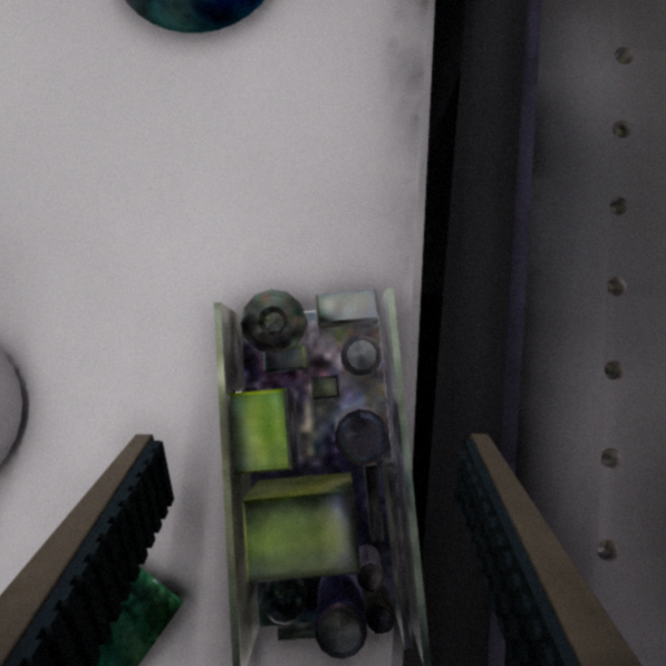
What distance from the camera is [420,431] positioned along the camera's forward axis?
0.875 metres

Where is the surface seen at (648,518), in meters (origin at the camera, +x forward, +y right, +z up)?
(0.119, 0.090, -0.053)

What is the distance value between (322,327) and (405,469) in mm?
52

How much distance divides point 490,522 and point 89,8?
21.8 centimetres

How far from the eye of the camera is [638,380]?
0.123 m

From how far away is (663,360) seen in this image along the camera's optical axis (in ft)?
0.406

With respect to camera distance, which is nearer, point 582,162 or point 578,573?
point 578,573

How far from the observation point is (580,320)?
125 millimetres

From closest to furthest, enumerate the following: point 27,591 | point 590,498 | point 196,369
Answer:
1. point 27,591
2. point 590,498
3. point 196,369

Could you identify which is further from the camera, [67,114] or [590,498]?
[67,114]

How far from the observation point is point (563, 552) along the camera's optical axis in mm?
73

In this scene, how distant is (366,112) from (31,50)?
12.8cm

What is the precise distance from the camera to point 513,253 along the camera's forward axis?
139 millimetres

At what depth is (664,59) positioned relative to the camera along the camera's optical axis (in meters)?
0.135

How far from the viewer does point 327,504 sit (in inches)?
4.39

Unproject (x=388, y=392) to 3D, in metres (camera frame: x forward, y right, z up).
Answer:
(0.134, 0.018, -0.019)

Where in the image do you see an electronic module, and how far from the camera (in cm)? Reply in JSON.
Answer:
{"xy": [340, 550], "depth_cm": 11.0}

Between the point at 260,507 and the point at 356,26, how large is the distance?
172mm
